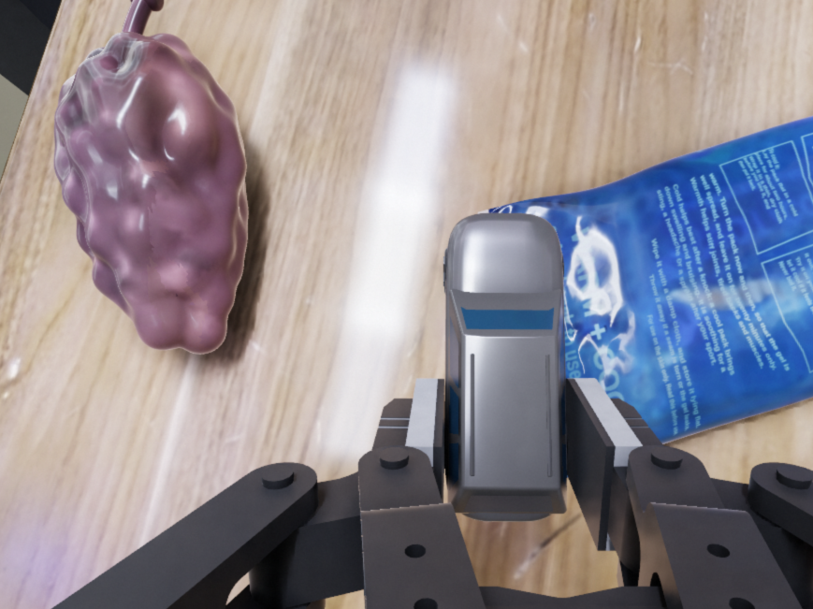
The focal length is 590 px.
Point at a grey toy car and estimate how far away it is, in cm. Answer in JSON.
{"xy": [494, 338], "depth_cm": 13.1}
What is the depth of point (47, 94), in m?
0.280
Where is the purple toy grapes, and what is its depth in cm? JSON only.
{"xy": [185, 253], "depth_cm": 22.1}
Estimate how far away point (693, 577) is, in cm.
6.5
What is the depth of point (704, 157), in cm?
26.0
